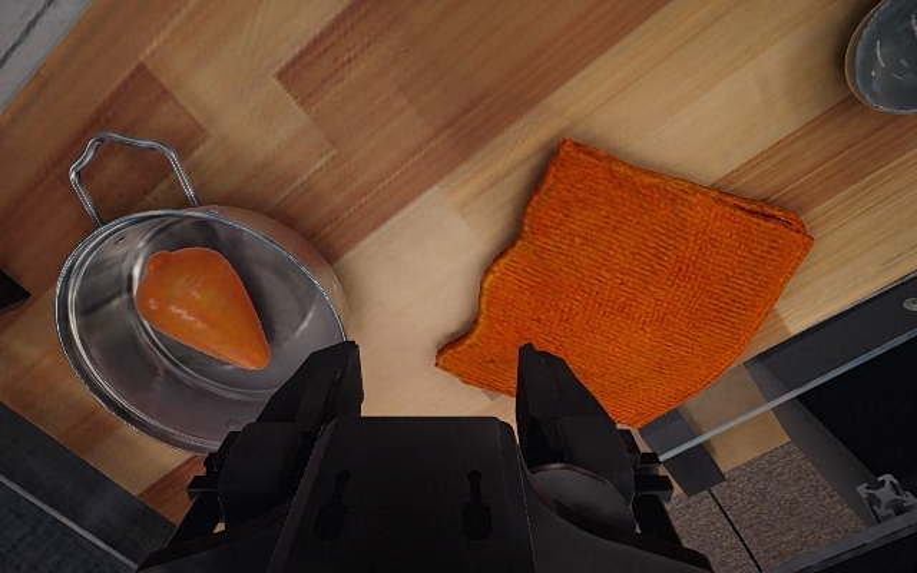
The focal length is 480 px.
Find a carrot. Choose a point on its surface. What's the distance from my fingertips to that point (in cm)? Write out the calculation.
Where the fingertips would meet: at (437, 374), depth ≈ 14.0 cm
Carrot: at (209, 324), depth ≈ 16.0 cm
Ahead = object depth - fingertip depth = 16.0 - 14.0 = 2.0 cm
Right of the fingertips ≈ -7.8 cm
Down from the fingertips ≈ -1.3 cm
Total distance = sqrt(ahead^2 + right^2 + down^2) = sqrt(2.0^2 + (-7.8)^2 + (-1.3)^2) = 8.2 cm
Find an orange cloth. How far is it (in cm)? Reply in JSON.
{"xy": [646, 335], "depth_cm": 17.8}
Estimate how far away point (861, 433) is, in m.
0.382
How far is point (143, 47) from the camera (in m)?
0.151
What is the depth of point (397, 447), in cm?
6.3
